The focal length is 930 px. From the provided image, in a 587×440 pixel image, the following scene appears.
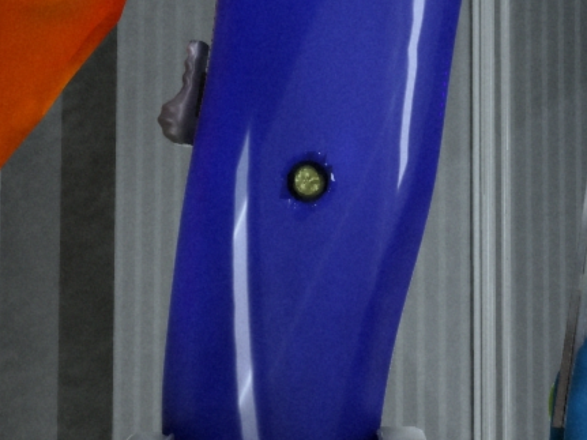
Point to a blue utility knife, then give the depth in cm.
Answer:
(273, 181), 12.1 cm

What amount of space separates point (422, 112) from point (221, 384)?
0.045 meters

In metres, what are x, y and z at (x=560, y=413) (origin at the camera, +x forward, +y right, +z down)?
(0.145, 0.042, 0.031)

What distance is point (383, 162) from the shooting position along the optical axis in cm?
12.1

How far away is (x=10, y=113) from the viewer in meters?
0.118

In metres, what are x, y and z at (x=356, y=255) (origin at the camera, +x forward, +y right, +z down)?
(0.121, 0.008, 0.005)

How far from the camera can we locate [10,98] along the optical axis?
119 mm

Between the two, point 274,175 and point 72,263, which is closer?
point 274,175

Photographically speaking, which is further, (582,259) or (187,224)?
(582,259)

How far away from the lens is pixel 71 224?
0.693 ft

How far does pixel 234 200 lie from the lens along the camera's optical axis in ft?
0.401

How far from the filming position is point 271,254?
4.77 inches

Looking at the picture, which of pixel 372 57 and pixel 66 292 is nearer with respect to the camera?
pixel 372 57

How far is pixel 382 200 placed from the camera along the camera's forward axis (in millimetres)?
121

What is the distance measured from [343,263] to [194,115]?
2.9 cm

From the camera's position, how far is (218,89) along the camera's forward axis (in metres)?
0.124
